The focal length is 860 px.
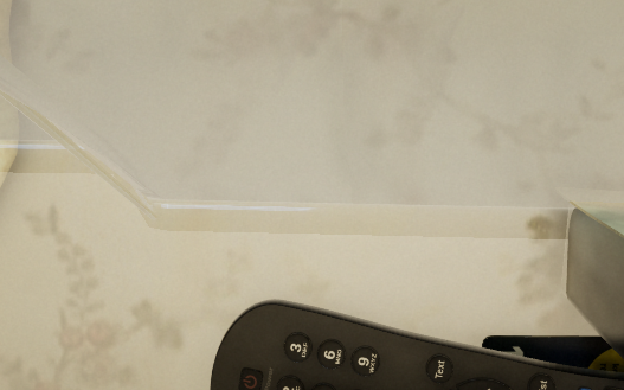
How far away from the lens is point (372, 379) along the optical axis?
25.9cm

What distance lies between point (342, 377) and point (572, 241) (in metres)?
0.095

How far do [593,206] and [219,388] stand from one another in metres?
0.129

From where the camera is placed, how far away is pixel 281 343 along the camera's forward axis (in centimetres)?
26.5

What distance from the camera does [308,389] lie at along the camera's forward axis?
26.2 centimetres

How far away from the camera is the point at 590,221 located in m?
0.275

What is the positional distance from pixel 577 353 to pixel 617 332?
32 millimetres

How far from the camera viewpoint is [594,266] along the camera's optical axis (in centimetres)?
26.9

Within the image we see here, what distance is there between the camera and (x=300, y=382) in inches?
10.28

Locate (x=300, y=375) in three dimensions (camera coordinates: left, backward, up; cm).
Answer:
(0.4, -26.3, -5.4)

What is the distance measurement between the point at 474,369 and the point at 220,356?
3.03 inches

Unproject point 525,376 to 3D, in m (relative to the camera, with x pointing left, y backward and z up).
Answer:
(-0.063, -0.256, -0.053)

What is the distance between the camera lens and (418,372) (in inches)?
10.17

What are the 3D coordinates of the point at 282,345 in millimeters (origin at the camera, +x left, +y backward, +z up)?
(9, -264, -46)

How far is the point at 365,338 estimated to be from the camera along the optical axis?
26.2cm

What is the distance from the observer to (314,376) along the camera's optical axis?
10.31 inches

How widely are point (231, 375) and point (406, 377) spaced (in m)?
0.054

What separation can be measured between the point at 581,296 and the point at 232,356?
0.376ft
